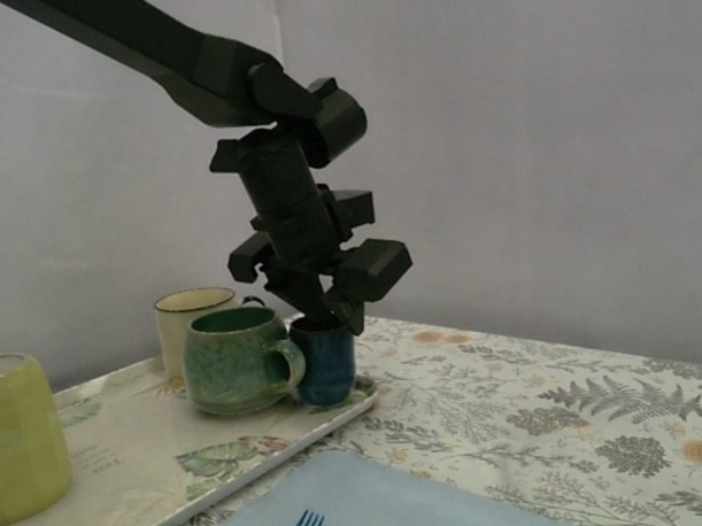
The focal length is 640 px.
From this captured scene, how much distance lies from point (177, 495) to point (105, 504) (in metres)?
0.055

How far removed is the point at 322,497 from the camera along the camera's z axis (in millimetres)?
513

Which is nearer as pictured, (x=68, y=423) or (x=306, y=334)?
(x=306, y=334)

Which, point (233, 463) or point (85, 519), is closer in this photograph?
point (85, 519)

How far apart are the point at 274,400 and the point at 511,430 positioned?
0.783ft

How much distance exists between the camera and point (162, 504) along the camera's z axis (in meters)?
0.528

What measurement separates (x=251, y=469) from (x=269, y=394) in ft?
0.420

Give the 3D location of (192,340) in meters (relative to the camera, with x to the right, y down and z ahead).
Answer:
(-0.152, 0.075, 0.654)

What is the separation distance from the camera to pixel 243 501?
526 millimetres

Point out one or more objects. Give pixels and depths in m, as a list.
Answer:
- light green mug (5, 396): 0.518 m
- teal green mug (251, 363): 0.642 m

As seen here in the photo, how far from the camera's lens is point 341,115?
57.9cm

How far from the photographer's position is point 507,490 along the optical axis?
491mm

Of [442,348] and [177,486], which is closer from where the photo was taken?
[177,486]

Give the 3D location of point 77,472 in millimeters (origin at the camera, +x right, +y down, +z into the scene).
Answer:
(-233, 180, 594)

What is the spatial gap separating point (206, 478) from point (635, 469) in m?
0.351

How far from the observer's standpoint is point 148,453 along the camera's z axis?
61.1 cm

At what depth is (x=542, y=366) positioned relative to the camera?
0.703 m

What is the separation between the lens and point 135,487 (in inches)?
21.93
